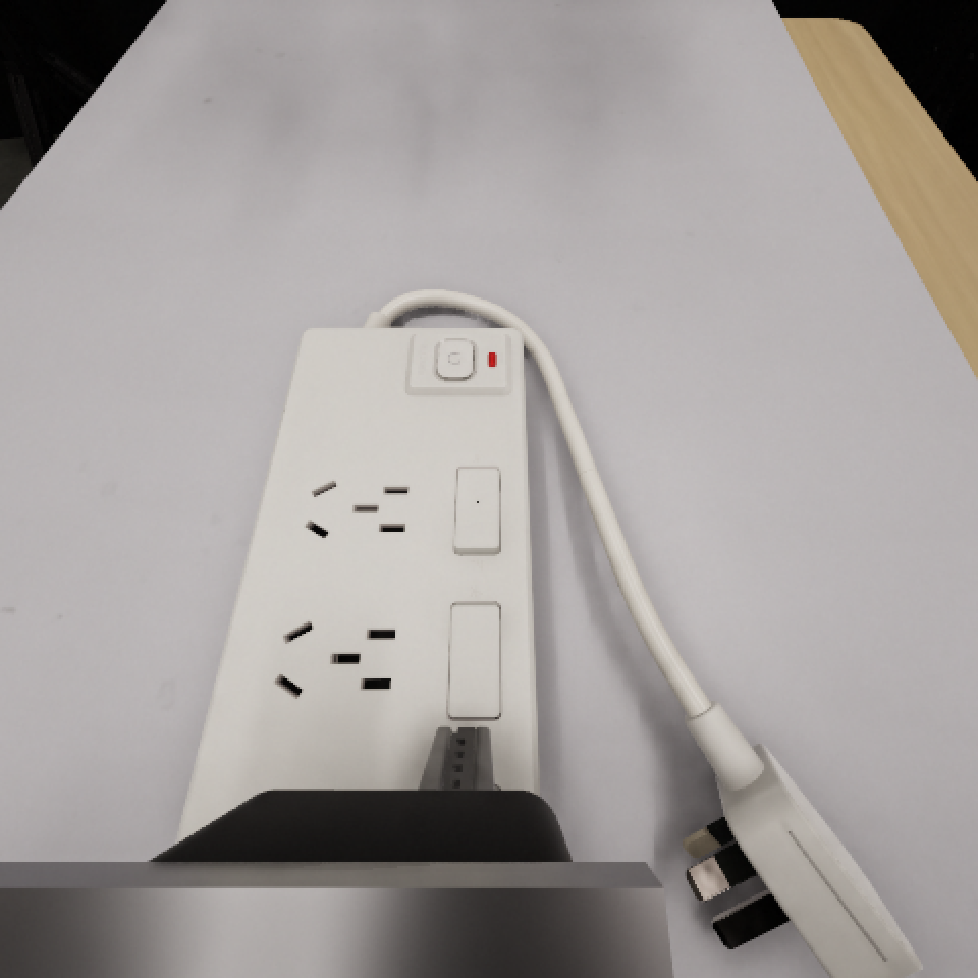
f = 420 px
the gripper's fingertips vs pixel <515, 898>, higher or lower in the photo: higher
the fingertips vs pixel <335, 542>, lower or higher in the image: lower
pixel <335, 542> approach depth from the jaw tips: 1.4 inches
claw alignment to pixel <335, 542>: 1.6 inches left, 1.9 inches up
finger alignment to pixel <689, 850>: 2.4 inches right, 1.3 inches down
